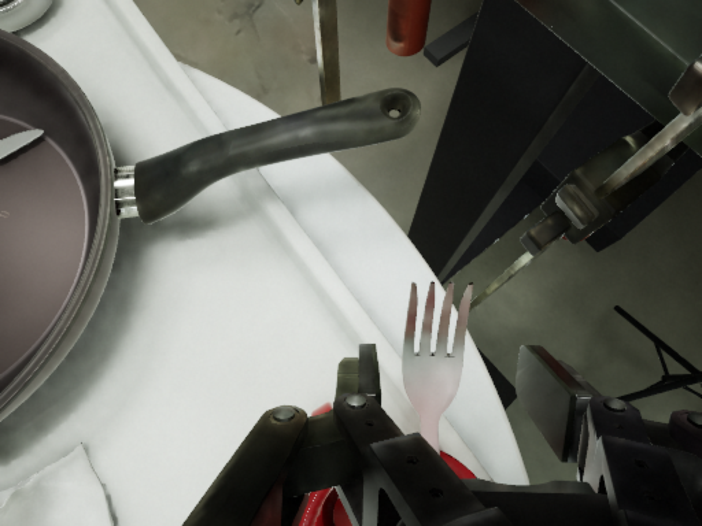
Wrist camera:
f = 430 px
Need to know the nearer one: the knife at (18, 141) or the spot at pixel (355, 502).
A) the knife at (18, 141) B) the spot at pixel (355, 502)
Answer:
B) the spot at pixel (355, 502)
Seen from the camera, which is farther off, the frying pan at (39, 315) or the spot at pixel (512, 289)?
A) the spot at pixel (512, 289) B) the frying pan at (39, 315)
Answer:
A) the spot at pixel (512, 289)
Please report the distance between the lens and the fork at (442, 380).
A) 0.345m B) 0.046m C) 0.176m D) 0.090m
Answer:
C) 0.176m
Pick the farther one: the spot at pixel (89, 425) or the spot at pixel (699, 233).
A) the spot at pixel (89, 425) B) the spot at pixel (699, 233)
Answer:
B) the spot at pixel (699, 233)
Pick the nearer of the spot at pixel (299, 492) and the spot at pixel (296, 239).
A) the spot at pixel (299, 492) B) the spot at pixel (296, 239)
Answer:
A) the spot at pixel (299, 492)
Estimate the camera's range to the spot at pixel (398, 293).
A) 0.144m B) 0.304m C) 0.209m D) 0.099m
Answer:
B) 0.304m
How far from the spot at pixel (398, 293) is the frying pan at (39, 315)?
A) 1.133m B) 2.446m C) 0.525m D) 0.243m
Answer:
D) 0.243m
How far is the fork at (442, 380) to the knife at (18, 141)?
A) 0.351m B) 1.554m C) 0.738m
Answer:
A) 0.351m
